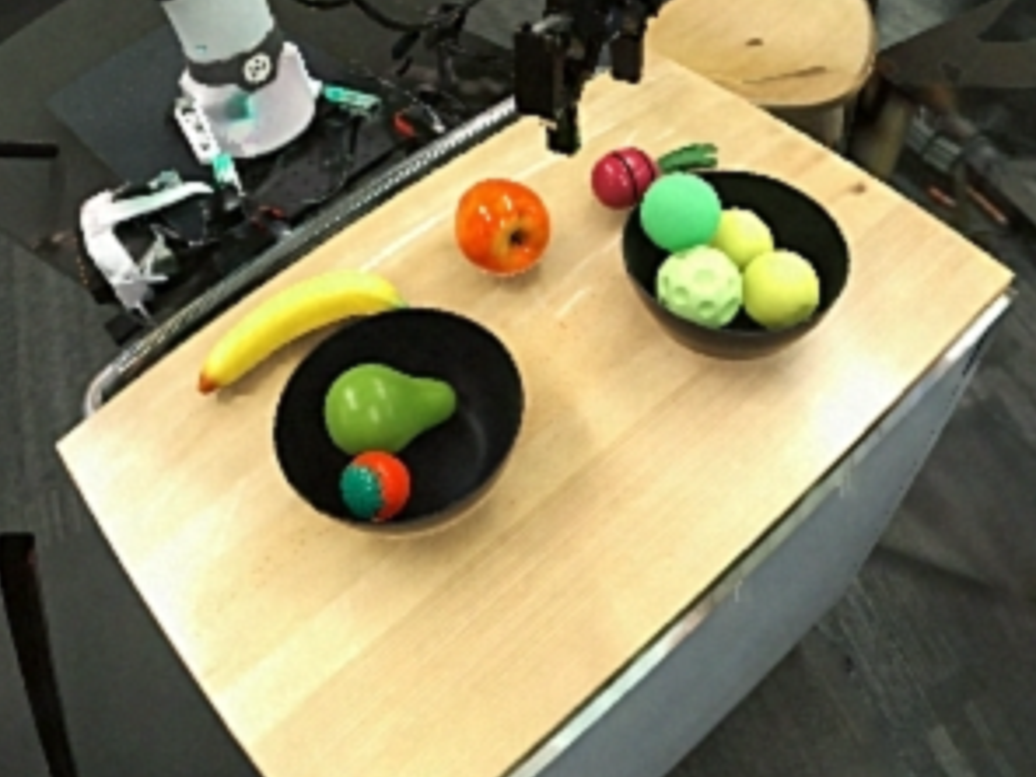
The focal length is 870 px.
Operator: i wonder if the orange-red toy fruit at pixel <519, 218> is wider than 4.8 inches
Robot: no
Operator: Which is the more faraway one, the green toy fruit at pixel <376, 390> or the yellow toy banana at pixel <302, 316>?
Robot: The yellow toy banana is further.
